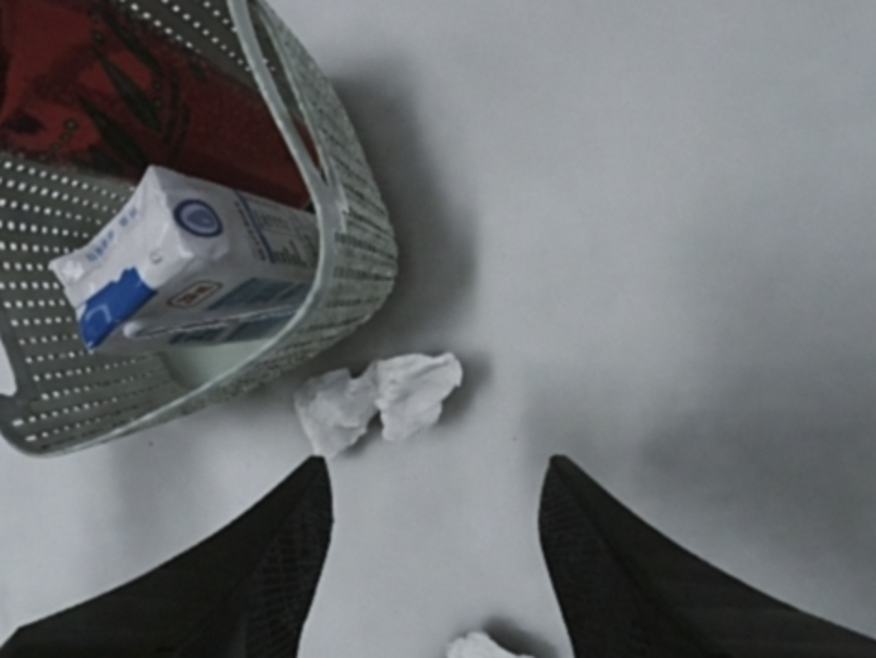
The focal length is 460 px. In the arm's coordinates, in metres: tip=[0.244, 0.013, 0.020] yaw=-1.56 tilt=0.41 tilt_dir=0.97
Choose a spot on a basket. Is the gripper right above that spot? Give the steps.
Basket: at (316, 331)
Going straight down, the gripper lands at: (514, 402)
Error right in the image ≈ -0.063 m
Error up in the image ≈ 0.037 m
Image right, in the arm's axes = (cos(yaw), sin(yaw)) = (cos(-1.56), sin(-1.56)) = (0.011, -1.000)
Image up, in the arm's axes = (-sin(yaw), cos(yaw)) = (1.000, 0.011)
Move = error right · image right + error up · image up = -0.063 · (0.011, -1.000) + 0.037 · (1.000, 0.011) = (0.036, 0.063) m
Goal = tip + move = (0.244, 0.013) + (0.036, 0.063) = (0.280, 0.076) m
Length of the move = √(0.036² + 0.063²) = 0.073 m
Lined up (within 0.02 m)? 0.073 ≥ 0.02, so no
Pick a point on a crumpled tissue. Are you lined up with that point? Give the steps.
Crumpled tissue: at (333, 394)
Going straight down, the gripper lands at: (514, 402)
Error right in the image ≈ -0.088 m
Error up in the image ≈ 0.002 m
Image right, in the arm's axes = (cos(yaw), sin(yaw)) = (cos(-1.56), sin(-1.56)) = (0.011, -1.000)
Image up, in the arm's axes = (-sin(yaw), cos(yaw)) = (1.000, 0.011)
Move = error right · image right + error up · image up = -0.088 · (0.011, -1.000) + 0.002 · (1.000, 0.011) = (0.001, 0.088) m
Goal = tip + move = (0.244, 0.013) + (0.001, 0.088) = (0.245, 0.101) m
Length of the move = √(0.001² + 0.088²) = 0.088 m
Lined up (within 0.02 m)? 0.088 ≥ 0.02, so no
